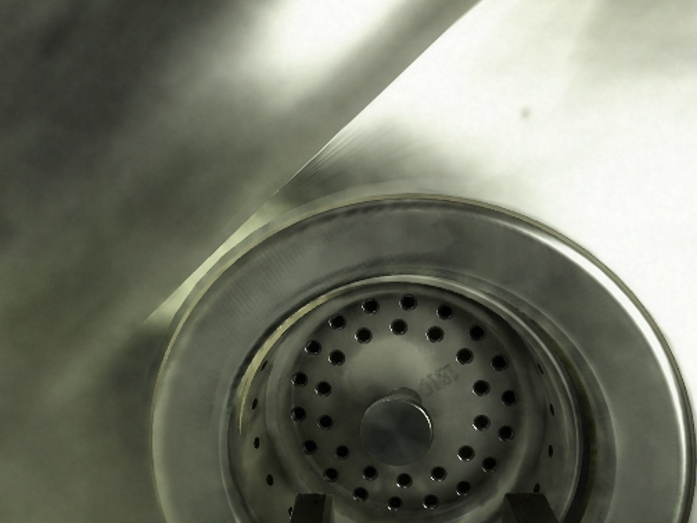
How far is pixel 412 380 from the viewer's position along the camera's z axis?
0.135 m

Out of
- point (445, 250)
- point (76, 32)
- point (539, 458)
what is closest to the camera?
point (76, 32)

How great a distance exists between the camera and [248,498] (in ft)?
0.400

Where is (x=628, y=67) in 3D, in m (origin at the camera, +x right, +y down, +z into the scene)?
(0.052, -0.036, 0.091)

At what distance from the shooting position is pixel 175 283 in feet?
0.356

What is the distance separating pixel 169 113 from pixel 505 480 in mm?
117

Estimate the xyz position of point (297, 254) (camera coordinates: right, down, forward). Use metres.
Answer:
(-0.011, -0.001, 0.108)

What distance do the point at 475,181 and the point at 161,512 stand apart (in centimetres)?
10.5

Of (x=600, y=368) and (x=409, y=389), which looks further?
(x=409, y=389)

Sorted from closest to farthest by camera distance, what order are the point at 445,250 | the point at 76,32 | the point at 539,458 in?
the point at 76,32 < the point at 445,250 < the point at 539,458

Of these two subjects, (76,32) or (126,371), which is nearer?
(76,32)

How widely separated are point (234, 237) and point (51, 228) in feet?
0.113

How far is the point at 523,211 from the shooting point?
0.324ft

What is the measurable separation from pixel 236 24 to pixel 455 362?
94mm

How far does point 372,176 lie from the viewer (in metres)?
0.102

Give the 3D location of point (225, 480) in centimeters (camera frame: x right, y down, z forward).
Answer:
(-2.9, 5.2, 12.1)

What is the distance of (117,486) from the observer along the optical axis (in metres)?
0.122

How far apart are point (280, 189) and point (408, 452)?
6.9cm

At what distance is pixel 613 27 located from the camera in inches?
3.53

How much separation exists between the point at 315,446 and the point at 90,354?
0.063m

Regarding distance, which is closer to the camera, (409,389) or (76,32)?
(76,32)

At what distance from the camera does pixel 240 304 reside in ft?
0.368

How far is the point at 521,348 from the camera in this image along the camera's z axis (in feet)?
0.400
